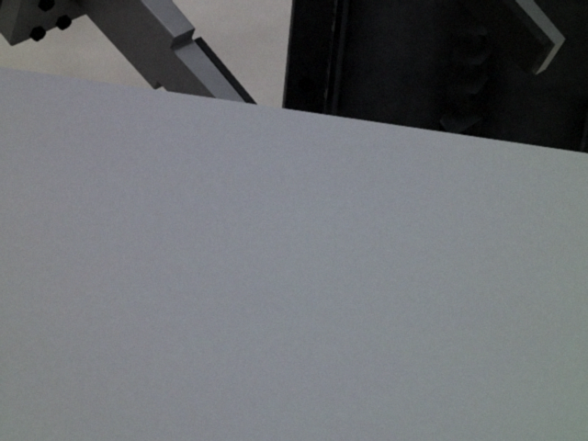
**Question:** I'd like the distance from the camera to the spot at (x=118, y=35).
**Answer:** Approximately 44.4 cm.

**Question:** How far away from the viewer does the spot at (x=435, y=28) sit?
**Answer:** Approximately 71.6 cm.

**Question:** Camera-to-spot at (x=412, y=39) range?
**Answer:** Approximately 72.0 cm.

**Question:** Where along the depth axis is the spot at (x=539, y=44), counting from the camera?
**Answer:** Approximately 46.9 cm.

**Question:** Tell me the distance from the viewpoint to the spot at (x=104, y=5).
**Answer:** Approximately 44.3 cm.

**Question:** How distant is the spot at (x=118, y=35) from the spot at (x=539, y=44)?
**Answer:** Approximately 11.0 cm.

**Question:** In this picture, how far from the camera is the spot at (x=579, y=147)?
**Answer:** Approximately 72.9 cm.

